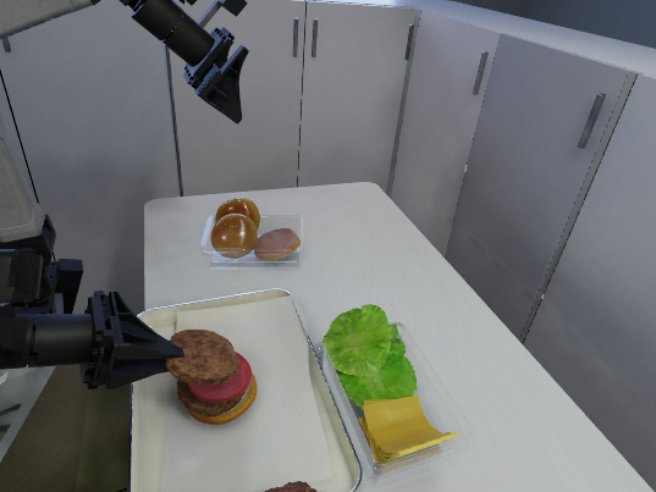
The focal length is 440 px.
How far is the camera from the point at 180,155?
55.34 inches

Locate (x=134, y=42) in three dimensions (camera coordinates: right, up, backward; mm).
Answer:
(-519, 552, -1181)

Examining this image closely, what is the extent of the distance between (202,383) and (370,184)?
80.5 cm

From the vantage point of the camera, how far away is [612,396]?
2.957 feet

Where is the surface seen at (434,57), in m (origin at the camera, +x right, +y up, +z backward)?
(0.327, 0.578, -1.312)

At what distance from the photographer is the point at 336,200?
1143mm

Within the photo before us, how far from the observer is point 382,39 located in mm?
1393

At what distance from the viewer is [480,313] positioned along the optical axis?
0.83 meters

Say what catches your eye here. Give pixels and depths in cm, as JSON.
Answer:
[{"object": "clear box", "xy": [436, 402], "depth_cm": 61.8}, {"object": "bun", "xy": [235, 414], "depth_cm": 60.2}, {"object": "brown patty", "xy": [205, 366], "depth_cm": 56.6}, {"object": "green lettuce leaf", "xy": [349, 327], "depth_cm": 64.5}, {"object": "yellow cheese slice", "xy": [387, 415], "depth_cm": 59.7}]

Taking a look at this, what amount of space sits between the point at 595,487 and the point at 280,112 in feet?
4.04

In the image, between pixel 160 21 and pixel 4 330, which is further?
pixel 160 21

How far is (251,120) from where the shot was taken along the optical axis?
4.629 feet

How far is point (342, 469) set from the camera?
575mm

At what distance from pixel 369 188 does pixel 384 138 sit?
0.47 m

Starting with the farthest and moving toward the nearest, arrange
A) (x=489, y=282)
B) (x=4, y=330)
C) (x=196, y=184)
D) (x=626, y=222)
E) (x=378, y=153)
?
(x=378, y=153)
(x=196, y=184)
(x=489, y=282)
(x=626, y=222)
(x=4, y=330)

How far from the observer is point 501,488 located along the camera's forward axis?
0.57 metres

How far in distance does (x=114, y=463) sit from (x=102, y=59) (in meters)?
1.17

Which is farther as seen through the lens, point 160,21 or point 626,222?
point 626,222
